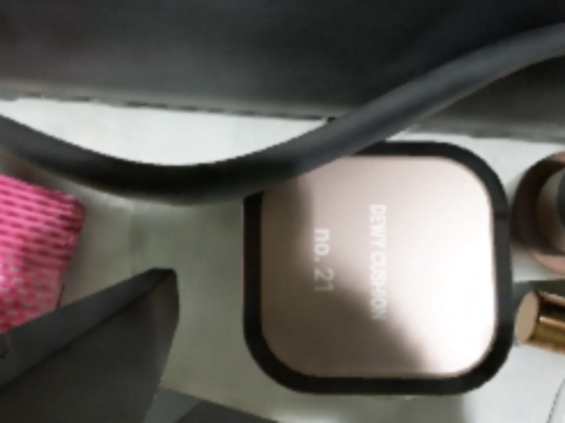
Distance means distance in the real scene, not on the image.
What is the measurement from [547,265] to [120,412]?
0.12m

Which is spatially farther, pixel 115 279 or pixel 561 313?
pixel 115 279

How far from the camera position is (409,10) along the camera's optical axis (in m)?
0.14

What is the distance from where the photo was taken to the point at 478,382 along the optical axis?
13.0cm

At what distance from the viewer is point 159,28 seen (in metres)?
0.16

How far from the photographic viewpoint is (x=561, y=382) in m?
0.22

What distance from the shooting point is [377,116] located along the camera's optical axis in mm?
130

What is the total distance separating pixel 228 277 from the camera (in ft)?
0.77

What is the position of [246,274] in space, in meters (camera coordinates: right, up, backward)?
(-0.008, -0.015, -0.138)

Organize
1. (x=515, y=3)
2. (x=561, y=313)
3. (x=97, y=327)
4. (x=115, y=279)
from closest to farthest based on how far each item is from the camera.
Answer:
(x=97, y=327) < (x=515, y=3) < (x=561, y=313) < (x=115, y=279)

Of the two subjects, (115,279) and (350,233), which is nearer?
(350,233)

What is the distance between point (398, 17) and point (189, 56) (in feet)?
0.22

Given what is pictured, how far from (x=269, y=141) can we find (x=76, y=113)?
0.08 m

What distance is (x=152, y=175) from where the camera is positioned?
131 millimetres

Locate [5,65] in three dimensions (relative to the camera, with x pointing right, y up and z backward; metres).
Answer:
(-0.094, 0.050, -0.211)

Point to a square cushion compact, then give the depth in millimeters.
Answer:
(398, 313), 131 millimeters

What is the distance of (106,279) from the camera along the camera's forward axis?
0.24m

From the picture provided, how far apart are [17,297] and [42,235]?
25mm
